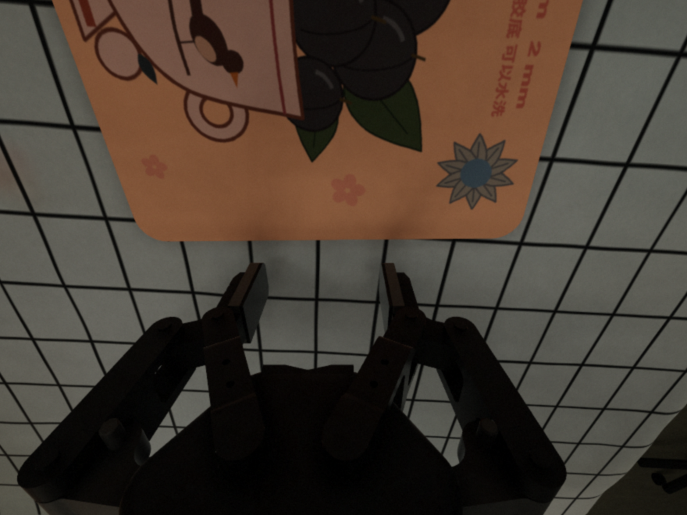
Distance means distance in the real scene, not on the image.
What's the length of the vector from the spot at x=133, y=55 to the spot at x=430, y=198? approx 14.6 centimetres
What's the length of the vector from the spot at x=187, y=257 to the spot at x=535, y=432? approx 17.9 centimetres
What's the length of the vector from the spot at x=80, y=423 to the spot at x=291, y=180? approx 11.7 centimetres
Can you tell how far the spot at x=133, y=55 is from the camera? 13.0 centimetres.
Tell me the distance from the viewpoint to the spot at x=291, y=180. It's 15.7 centimetres away.
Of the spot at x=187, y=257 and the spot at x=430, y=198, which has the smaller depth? It looks like the spot at x=430, y=198 is nearer.
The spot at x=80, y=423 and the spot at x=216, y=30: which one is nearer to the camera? The nearer one is the spot at x=80, y=423.
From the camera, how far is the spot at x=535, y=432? It's about 8.8 centimetres away.
